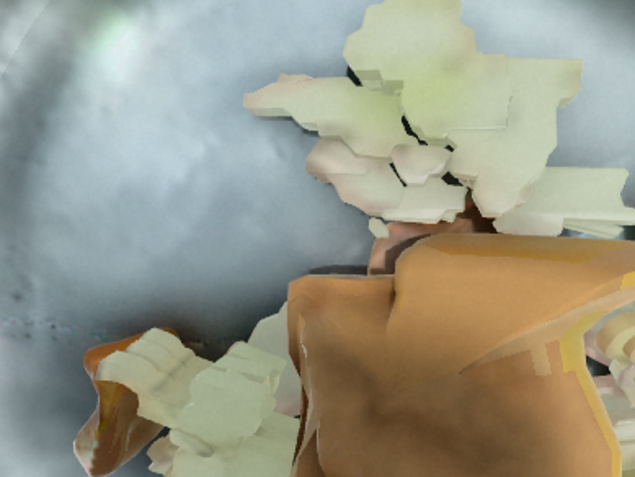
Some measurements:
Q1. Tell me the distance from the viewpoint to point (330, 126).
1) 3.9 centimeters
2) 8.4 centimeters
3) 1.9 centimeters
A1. 2

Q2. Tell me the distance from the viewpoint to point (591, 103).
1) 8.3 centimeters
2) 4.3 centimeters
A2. 1

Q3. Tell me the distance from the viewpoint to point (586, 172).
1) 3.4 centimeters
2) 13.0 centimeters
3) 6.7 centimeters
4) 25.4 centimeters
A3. 3

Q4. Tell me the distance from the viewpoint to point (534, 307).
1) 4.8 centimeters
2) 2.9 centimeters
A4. 1

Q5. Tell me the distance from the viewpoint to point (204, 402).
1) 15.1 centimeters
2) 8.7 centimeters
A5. 2

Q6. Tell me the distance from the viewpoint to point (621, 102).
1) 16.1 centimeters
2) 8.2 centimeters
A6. 2

